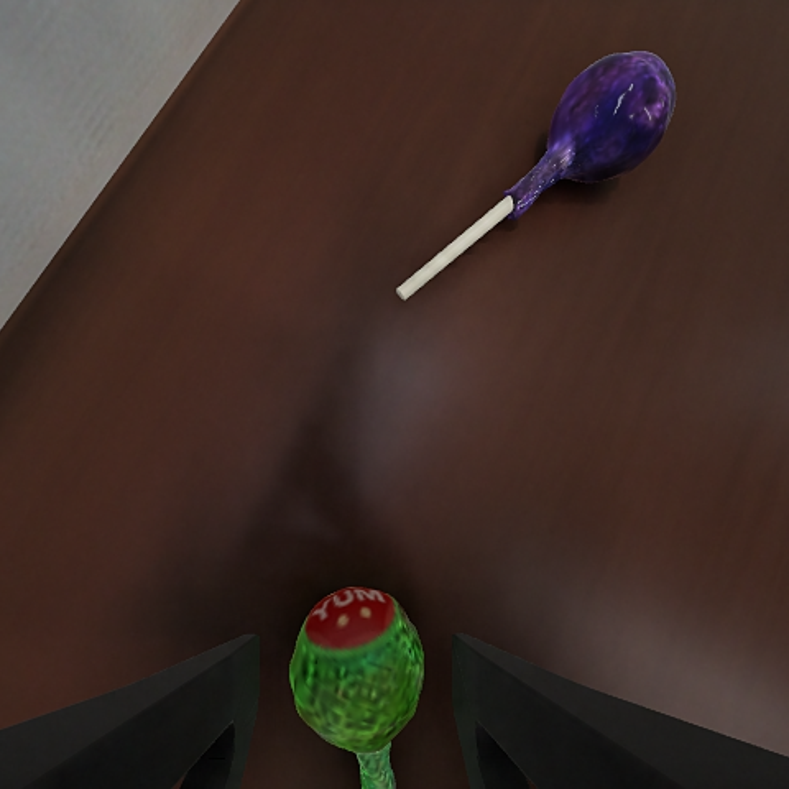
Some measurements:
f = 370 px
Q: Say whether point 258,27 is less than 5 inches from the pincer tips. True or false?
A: false
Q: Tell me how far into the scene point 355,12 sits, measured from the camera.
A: 4.4 inches
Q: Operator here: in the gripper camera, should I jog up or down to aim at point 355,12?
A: up
